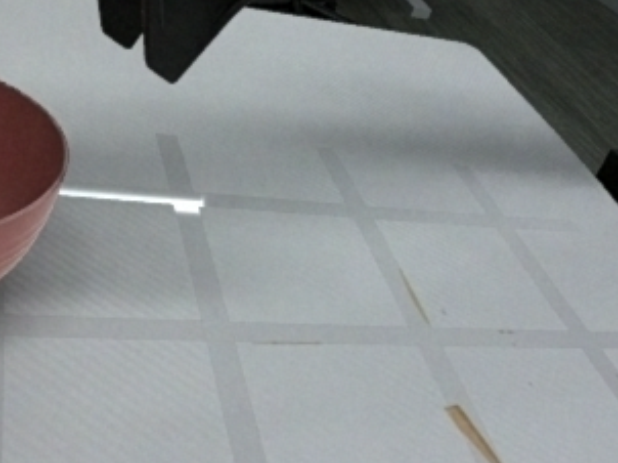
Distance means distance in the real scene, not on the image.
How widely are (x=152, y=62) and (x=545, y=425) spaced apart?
21.6 centimetres

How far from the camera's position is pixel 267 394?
318 mm

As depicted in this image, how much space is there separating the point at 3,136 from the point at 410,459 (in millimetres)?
201

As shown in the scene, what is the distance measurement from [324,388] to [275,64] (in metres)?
0.292

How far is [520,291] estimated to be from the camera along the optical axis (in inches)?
16.72

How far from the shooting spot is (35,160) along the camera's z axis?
325mm

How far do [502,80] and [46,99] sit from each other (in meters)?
0.361

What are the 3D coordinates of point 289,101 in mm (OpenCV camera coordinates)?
(-12, -80, 525)

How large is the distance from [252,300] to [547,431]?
0.131 meters

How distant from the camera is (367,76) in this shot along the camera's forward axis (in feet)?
1.938

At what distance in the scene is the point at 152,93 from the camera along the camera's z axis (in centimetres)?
48.3

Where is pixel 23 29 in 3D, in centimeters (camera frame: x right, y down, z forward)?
(-17.1, -12.1, 50.2)

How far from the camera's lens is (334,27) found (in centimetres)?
65.1

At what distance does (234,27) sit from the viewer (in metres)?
0.595

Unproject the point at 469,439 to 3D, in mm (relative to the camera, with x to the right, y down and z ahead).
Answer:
(62, 80, 330)

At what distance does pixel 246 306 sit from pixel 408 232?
0.119m

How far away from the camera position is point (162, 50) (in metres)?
0.250

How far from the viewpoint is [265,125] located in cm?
49.0
